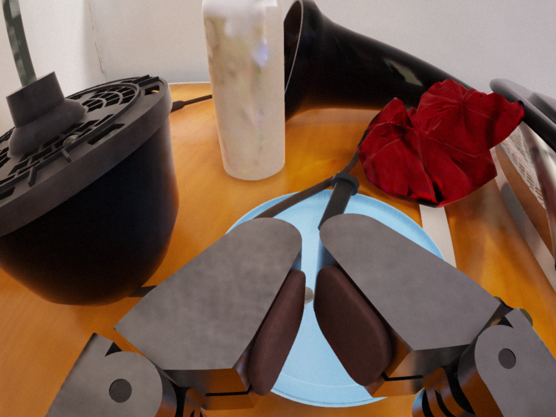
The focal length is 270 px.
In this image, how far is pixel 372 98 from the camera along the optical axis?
0.230 metres

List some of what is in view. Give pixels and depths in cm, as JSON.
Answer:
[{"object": "black power cord", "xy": [314, 191], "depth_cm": 16.3}, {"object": "red cloth", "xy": [391, 149], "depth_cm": 16.9}, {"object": "white spray bottle", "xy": [259, 34], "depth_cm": 12.5}, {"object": "wire fan guard", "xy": [527, 168], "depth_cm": 13.0}, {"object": "black fan motor assembly", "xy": [82, 151], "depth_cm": 6.5}]

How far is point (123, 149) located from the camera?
7.3 cm

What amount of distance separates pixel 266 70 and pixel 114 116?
0.307 ft

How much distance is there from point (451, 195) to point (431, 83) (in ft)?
0.487

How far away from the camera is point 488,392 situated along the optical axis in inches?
1.18

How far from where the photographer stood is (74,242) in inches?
2.81

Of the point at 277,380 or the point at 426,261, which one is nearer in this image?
the point at 426,261

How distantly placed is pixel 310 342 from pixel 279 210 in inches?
2.79

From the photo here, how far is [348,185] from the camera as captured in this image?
6.15 inches

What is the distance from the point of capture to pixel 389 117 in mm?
200

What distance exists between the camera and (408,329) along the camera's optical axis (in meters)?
0.046

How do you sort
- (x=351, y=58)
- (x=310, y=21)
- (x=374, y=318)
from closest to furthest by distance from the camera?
1. (x=374, y=318)
2. (x=310, y=21)
3. (x=351, y=58)

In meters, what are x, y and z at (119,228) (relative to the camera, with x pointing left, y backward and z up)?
(0.058, -0.086, -0.007)

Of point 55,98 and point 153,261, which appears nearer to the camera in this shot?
point 55,98

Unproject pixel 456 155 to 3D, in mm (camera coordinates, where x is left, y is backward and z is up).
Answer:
(-125, -156, 37)

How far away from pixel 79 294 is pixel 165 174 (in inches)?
2.55

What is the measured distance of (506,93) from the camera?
142mm
